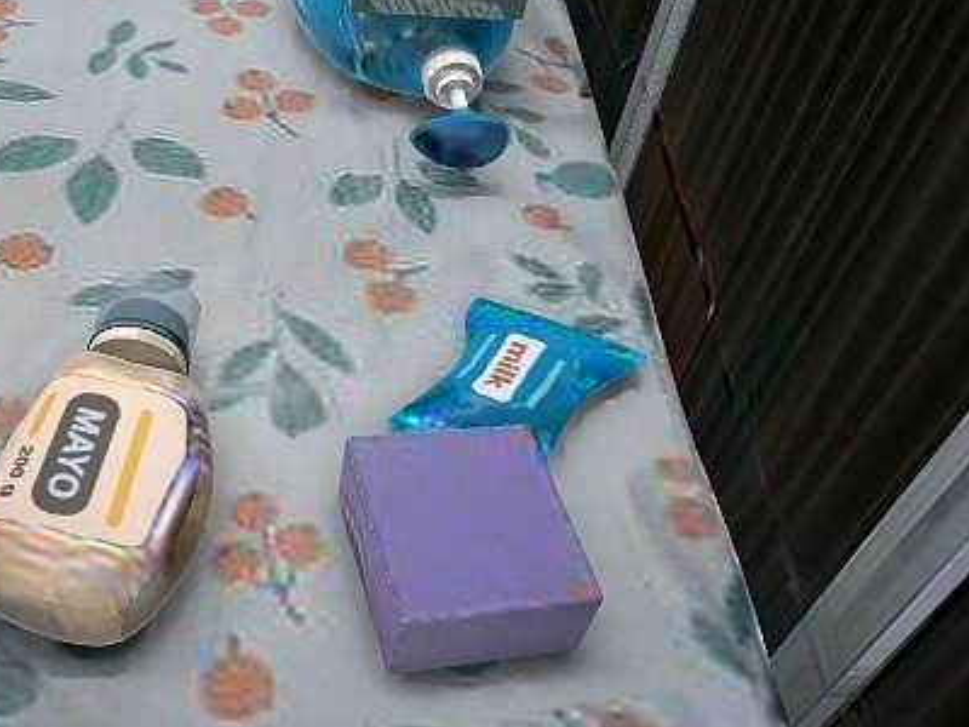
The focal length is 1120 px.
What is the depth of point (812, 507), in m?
0.740
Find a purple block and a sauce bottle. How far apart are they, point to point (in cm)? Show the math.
Purple block: pixel (488, 551), depth: about 39.8 cm
Sauce bottle: pixel (76, 565), depth: about 38.0 cm
Gap in the image plane: about 14.2 cm
Depth gap = 39.8 - 38.0 = 1.8 cm
Straight-line distance = sqrt(gap in the image plane^2 + depth gap^2) = sqrt(14.2^2 + 1.8^2) = 14.3 cm
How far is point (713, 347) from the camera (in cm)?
89.5
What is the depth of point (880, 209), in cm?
67.0
